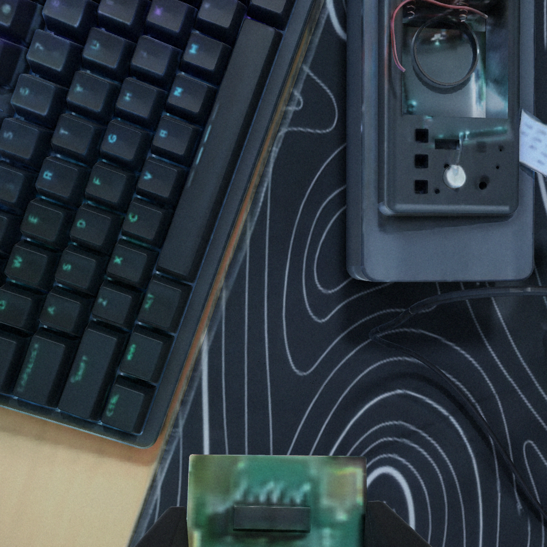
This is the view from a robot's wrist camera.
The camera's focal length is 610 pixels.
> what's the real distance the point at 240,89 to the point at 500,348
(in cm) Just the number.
17.1
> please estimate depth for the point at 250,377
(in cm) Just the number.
29.1
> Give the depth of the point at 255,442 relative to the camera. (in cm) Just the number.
29.2
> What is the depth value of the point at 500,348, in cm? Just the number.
29.4
